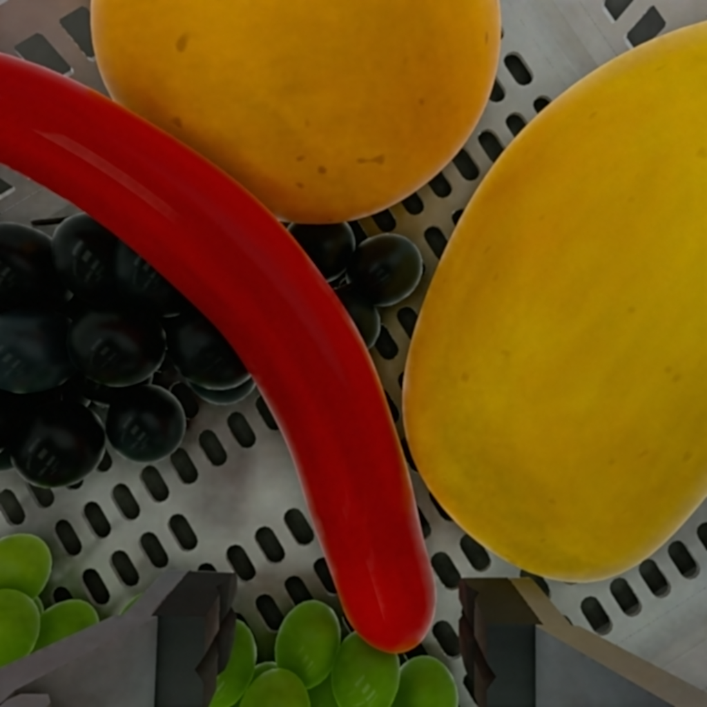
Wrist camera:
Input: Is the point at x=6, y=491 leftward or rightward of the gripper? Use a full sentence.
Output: With the gripper as reference, the point at x=6, y=491 sits to the left.
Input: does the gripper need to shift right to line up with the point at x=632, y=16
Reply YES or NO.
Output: YES
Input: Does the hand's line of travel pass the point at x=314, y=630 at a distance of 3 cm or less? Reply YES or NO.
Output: YES
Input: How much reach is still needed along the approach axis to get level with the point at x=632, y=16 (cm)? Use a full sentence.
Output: The point at x=632, y=16 lies ahead of the gripper tips, along the gripper axis, by 0.5 cm.
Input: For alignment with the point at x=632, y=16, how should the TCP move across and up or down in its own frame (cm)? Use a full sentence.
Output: The alignment correction needed for the point at x=632, y=16 in the tool frame is 7.1 cm to the right and 14.0 cm up.
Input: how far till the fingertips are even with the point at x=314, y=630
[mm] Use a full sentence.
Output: Ignoring sideways offset, the point at x=314, y=630 is ahead of the fingertips along the gripper's axis by 7 mm.
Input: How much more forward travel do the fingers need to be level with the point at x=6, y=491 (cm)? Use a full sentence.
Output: Projected onto the approach axis, the distance from the fingertips to the point at x=6, y=491 comes to 2.9 cm.
